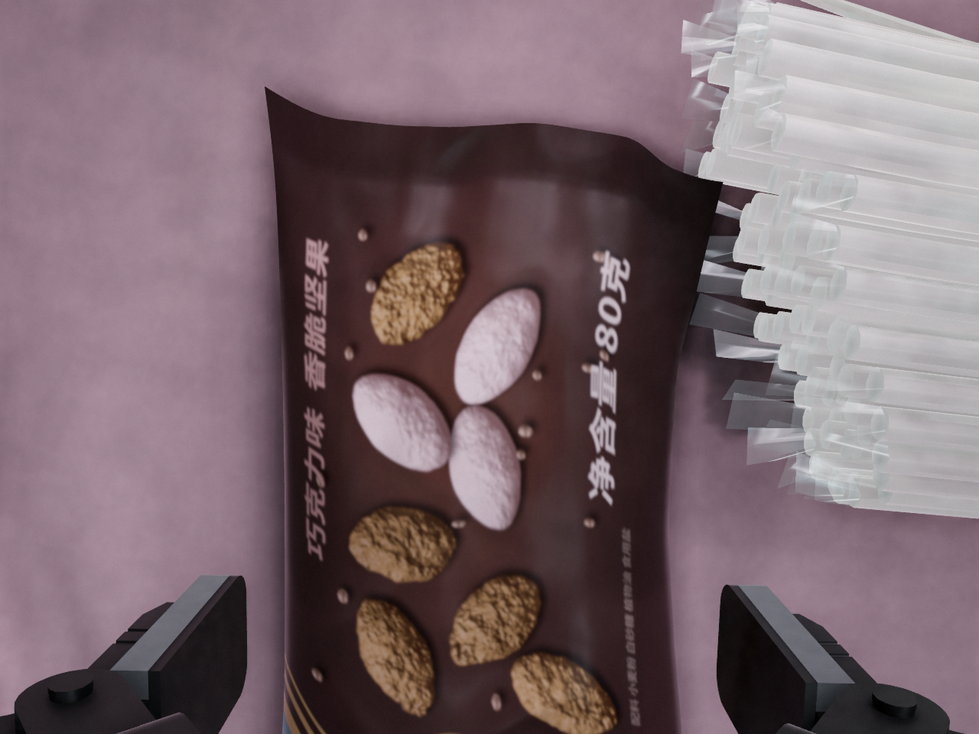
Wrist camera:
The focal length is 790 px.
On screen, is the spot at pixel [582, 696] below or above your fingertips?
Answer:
Below
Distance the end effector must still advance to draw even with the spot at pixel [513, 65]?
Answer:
1.6 inches
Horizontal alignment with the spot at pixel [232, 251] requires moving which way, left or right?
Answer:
Left
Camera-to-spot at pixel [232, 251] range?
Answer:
7.1 inches
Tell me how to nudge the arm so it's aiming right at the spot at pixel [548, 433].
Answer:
Right: 0.5 inches and up: 1.3 inches
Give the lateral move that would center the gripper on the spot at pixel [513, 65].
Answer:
Right: 0.3 inches
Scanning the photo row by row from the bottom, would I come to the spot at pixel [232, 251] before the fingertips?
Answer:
No
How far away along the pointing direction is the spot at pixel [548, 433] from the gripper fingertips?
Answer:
0.4 inches
